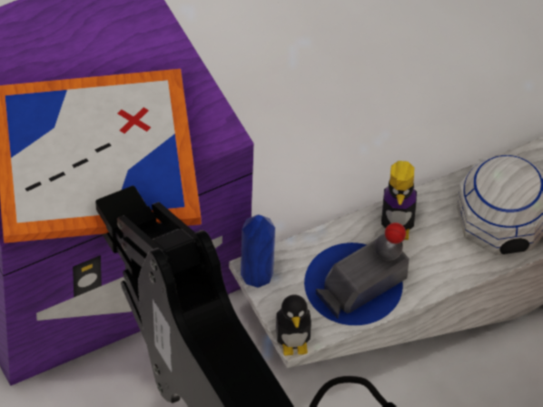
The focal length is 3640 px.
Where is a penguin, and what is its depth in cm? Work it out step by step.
Position in the image: (292, 324)
Endpoints: (276, 325), (311, 325)
Span in the image = 311 - 276 = 35 px
Actual span ~ 1.5 cm
Distance = focal length * actual span / span in the image = 3640 * 1.5 / 35 = 156.0 cm
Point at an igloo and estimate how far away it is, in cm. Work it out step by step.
Position in the image: (513, 225)
Endpoints: (499, 155), (499, 255)
Span in the image = 255 - 155 = 100 px
Actual span ~ 4.3 cm
Distance = focal length * actual span / span in the image = 3640 * 4.3 / 100 = 156.5 cm
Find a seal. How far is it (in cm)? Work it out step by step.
Position in the image: (350, 286)
Endpoints: (325, 304), (403, 247)
Span in the image = sqrt((403 - 325)**2 + (304 - 247)**2) = 97 px
Actual span ~ 4.1 cm
Distance = focal length * actual span / span in the image = 3640 * 4.1 / 97 = 153.9 cm
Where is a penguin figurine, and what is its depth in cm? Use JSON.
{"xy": [395, 209], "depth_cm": 155.1}
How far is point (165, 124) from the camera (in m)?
1.50
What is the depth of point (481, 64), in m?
1.67
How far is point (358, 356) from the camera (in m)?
1.58
